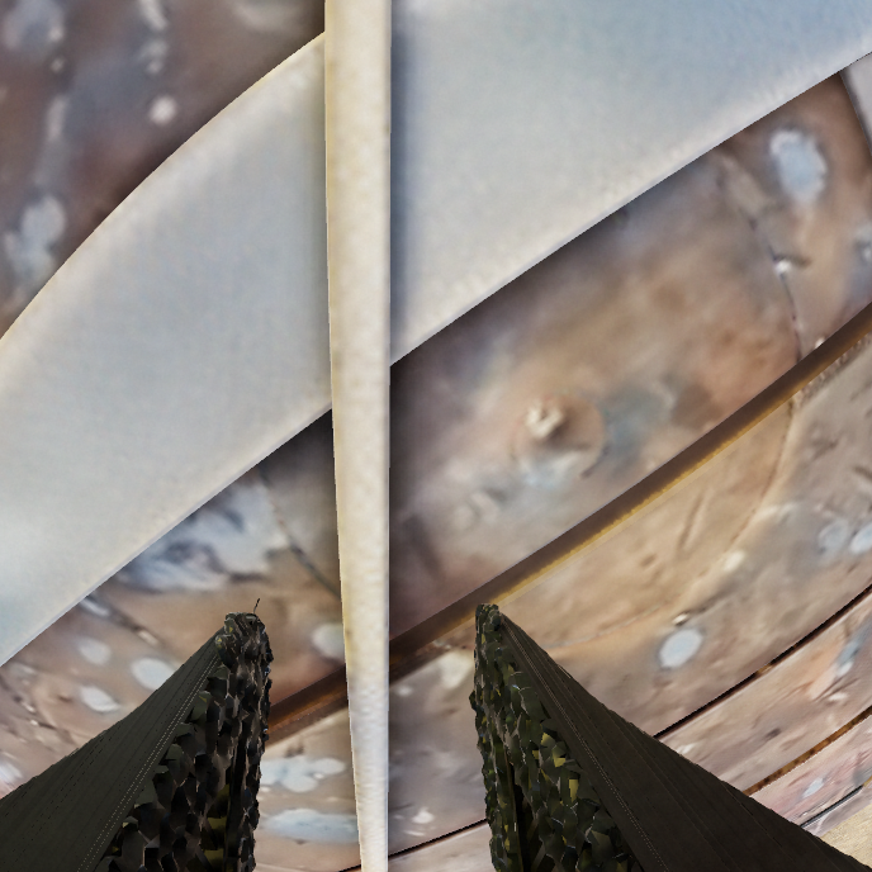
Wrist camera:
Query: Is the arm lined up on pixel 62,350, give or take 1 in? Write 1 for yes and 0 for no.
Result: 0
Query: Along the approach direction, how far is pixel 574,213 past the fingertips?
Result: About 0.3 in.
Query: Which horizontal and vertical shift centers the end effector on pixel 574,213?
Result: 1.1 in to the right and 2.7 in up.
Query: Pixel 62,350 — depth?
Result: About 3.1 in.
